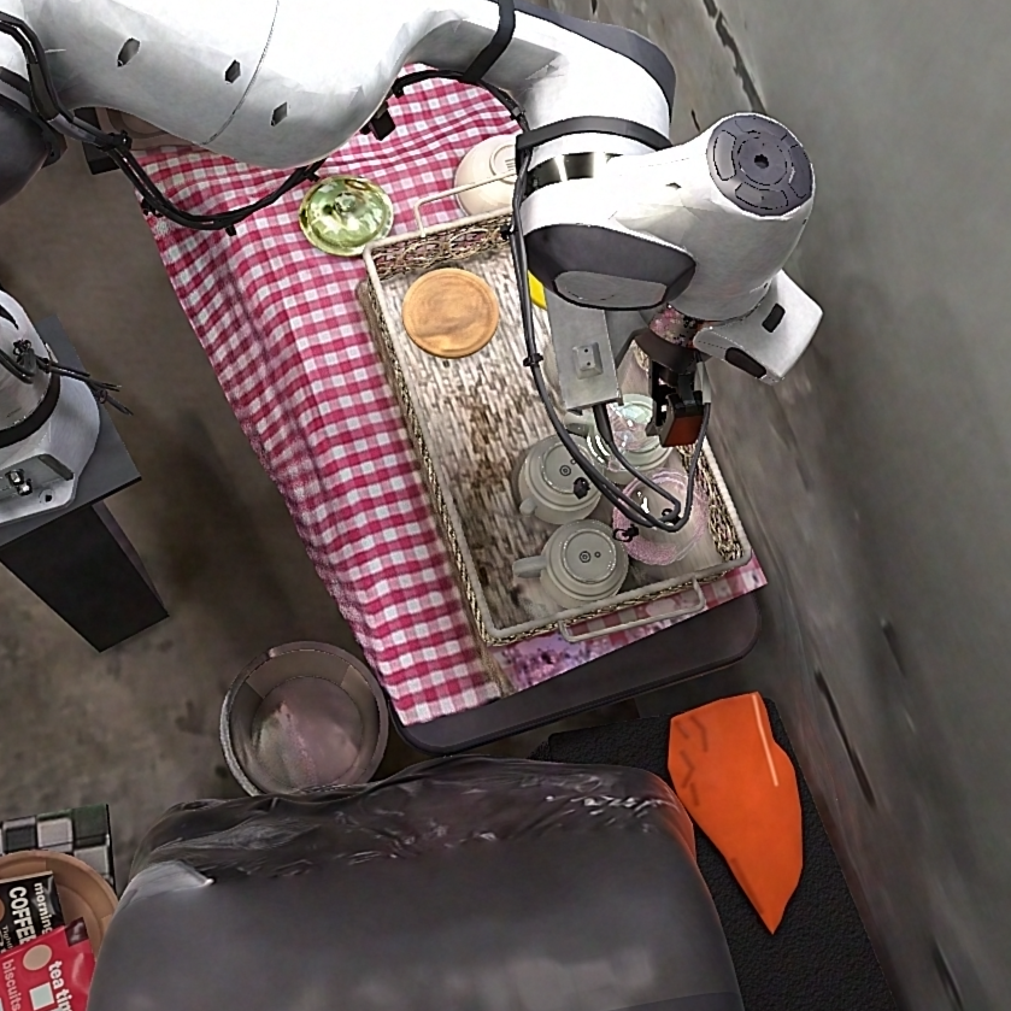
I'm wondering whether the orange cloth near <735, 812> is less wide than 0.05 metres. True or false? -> False
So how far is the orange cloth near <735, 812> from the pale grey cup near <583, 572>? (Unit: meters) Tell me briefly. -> 0.28 metres
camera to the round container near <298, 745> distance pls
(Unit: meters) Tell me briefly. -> 1.72 metres, roughly.
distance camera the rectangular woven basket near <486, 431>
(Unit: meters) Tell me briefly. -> About 1.29 metres.
